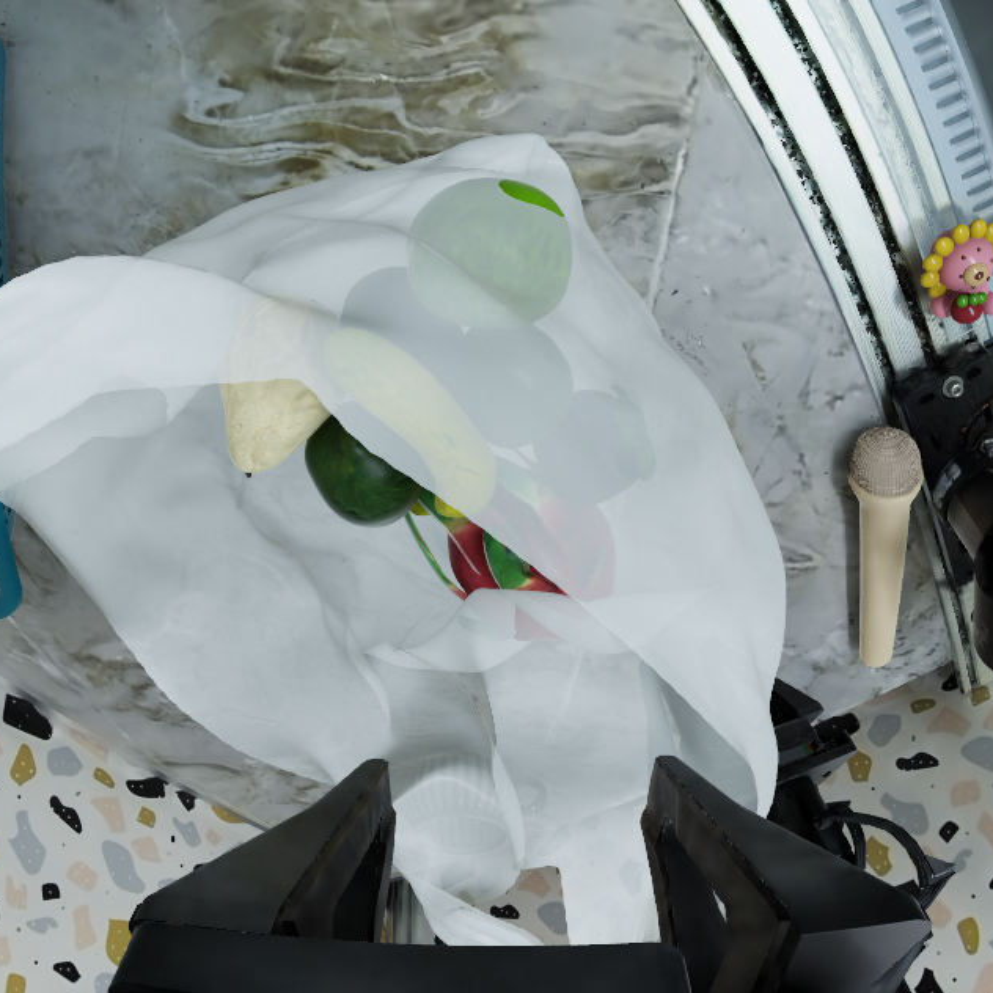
- In the gripper's own coordinates, how far up or down is the point at <567, 38> from its approach axis, in m?
- About 0.222 meters up.
- Say whether the beige microphone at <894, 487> is less than 0.28 meters from the pincer tips. (Y/N)
- N
- What left/right and up/down correction puts the point at <630, 200> dead ahead of the jaws, in m?
- Adjust 0.058 meters to the right and 0.147 meters up.
